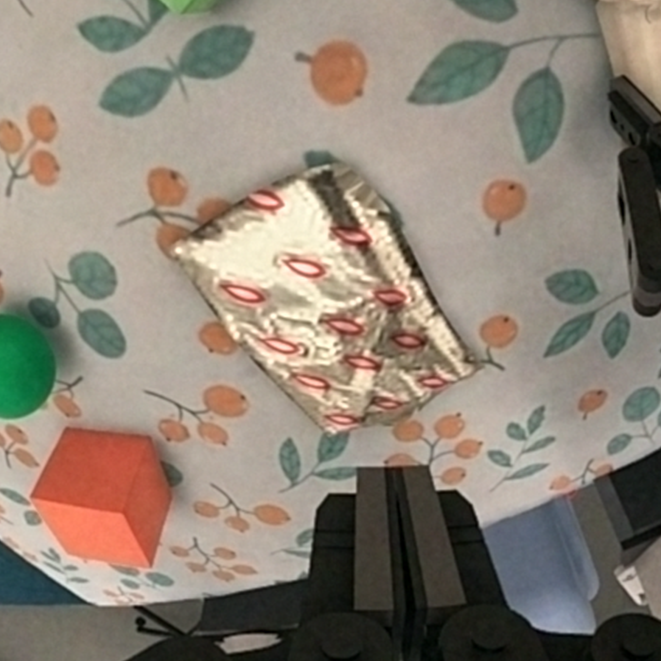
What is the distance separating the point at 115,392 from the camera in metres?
0.31

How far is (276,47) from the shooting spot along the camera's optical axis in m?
0.19

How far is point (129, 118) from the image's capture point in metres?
0.21

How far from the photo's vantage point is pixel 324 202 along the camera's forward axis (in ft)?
0.76

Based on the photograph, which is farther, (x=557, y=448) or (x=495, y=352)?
(x=557, y=448)

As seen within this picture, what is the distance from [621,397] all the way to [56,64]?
1.262ft

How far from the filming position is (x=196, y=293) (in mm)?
266

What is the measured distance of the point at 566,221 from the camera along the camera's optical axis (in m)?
0.24

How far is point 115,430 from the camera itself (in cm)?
33.4

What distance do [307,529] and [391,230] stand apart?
10.29 inches

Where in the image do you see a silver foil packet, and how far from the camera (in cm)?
[324,241], 24.1 cm

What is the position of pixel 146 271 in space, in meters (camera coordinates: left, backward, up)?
(0.097, -0.259, 0.029)

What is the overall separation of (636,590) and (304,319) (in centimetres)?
53.4

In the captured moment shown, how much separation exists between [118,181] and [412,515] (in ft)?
0.71

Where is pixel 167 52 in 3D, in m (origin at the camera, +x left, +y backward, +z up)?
(0.073, -0.194, 0.119)

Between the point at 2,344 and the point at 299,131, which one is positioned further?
the point at 2,344

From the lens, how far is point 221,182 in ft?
0.76

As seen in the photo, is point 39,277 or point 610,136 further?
point 39,277

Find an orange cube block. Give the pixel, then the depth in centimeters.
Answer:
[120,478], 30.1 centimeters
